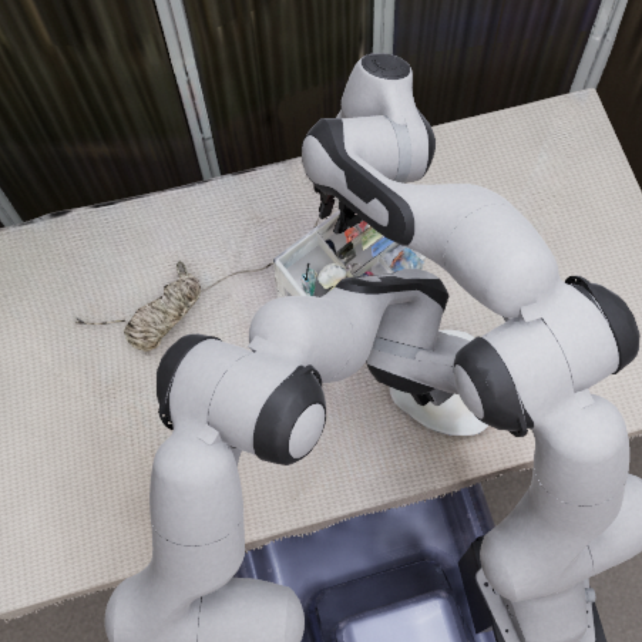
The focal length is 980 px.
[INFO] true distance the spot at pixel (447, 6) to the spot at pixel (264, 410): 4 feet
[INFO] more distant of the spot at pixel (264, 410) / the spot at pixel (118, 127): the spot at pixel (118, 127)
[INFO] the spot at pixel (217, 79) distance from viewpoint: 6 feet
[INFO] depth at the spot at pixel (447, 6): 7 feet
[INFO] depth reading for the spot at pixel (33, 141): 7 feet
